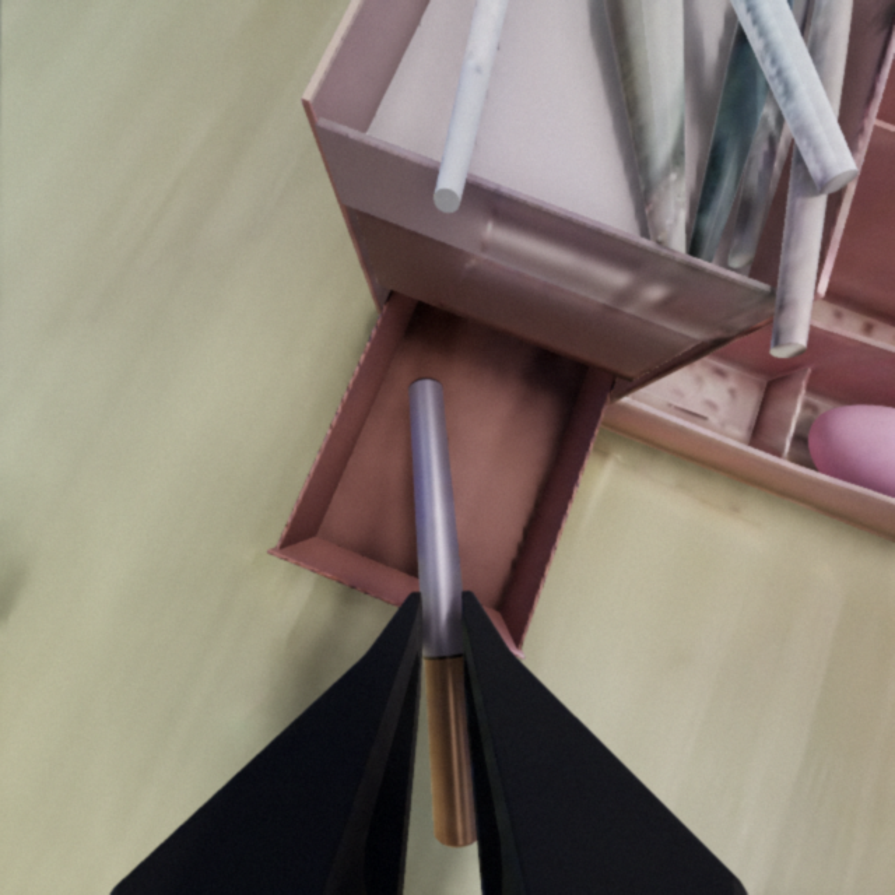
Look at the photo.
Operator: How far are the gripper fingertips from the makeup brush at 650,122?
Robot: Around 12.9 cm to the makeup brush at 650,122.
